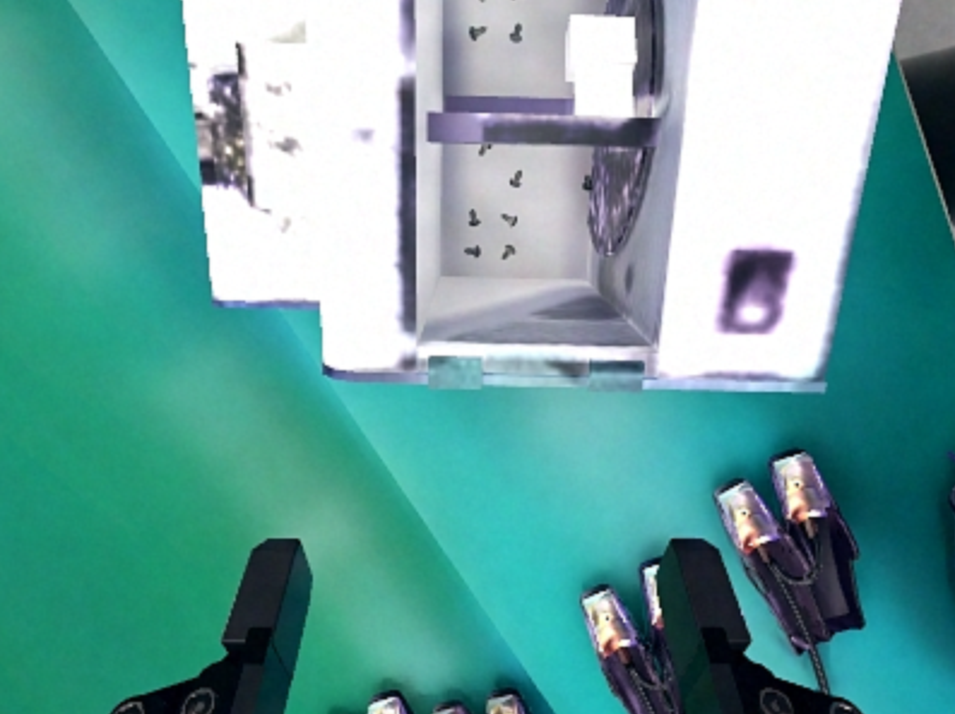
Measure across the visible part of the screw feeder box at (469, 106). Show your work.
True size ≈ 18.2 cm
Edge pixels: (193, 106), (880, 106)
Apparent size = 880 − 193 = 687 px
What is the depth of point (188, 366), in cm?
30.0
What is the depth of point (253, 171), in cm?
17.0
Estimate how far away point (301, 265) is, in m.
0.196
